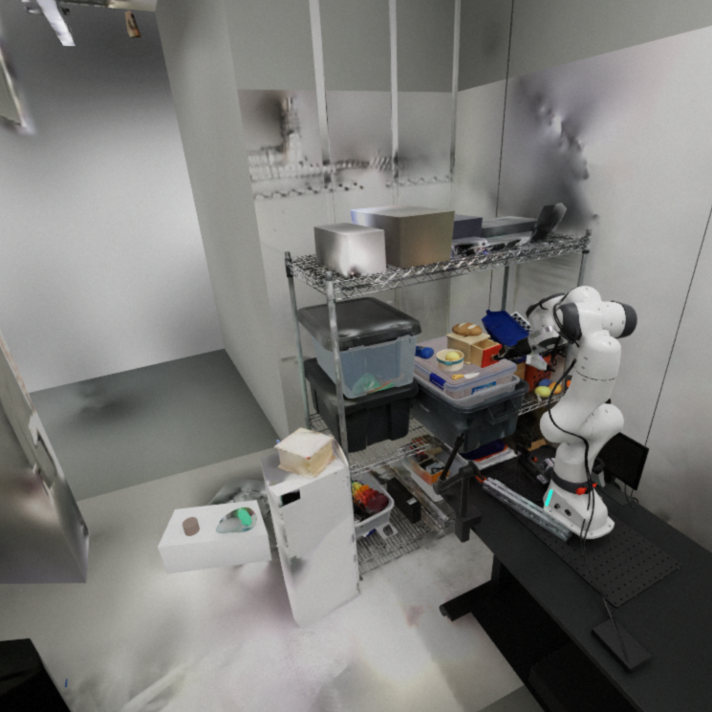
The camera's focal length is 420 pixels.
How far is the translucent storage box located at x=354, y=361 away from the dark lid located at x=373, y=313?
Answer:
0.32 m.
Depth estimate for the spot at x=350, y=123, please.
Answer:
2.40 m.
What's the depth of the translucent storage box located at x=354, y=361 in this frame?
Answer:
1.74 m.
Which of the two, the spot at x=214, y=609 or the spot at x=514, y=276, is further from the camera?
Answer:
The spot at x=514, y=276.
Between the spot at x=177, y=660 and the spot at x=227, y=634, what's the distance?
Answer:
0.22 m.
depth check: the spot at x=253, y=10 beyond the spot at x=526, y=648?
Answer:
Yes.
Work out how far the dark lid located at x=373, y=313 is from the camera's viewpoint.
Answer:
1.96 m.
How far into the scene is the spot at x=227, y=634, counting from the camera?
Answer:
1.90 m.
